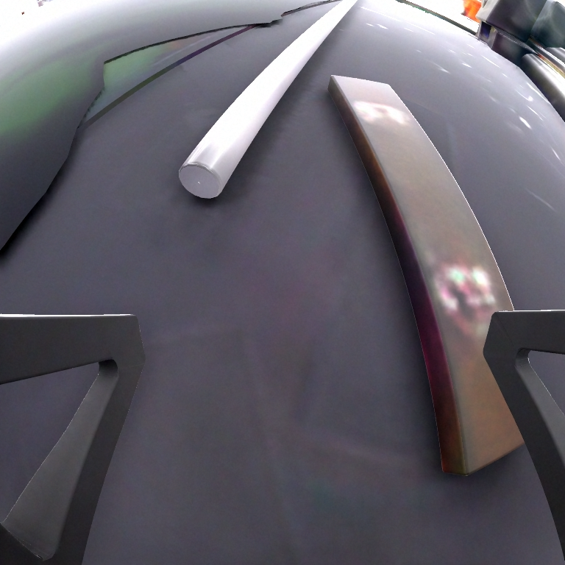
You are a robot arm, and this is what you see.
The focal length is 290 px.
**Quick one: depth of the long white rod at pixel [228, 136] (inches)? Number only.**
5.0

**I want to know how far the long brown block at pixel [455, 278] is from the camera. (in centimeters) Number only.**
11.1

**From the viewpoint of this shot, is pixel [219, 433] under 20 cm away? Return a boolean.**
true

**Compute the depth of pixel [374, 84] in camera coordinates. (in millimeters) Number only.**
187

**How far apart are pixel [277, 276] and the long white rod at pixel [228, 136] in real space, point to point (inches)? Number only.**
2.8

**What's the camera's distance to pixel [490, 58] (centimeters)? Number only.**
48.5

